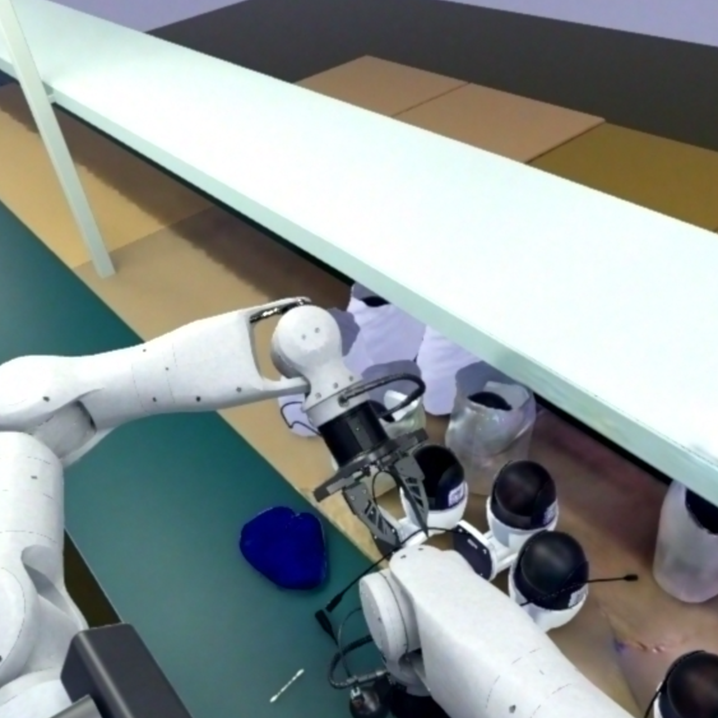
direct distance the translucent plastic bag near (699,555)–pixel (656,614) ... 0.11 m
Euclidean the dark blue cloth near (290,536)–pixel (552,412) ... 0.56 m
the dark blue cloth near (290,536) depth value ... 1.25 m
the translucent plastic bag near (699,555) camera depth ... 1.04 m
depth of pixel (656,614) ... 1.08 m
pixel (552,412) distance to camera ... 1.44 m
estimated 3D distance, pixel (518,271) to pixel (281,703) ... 0.69 m
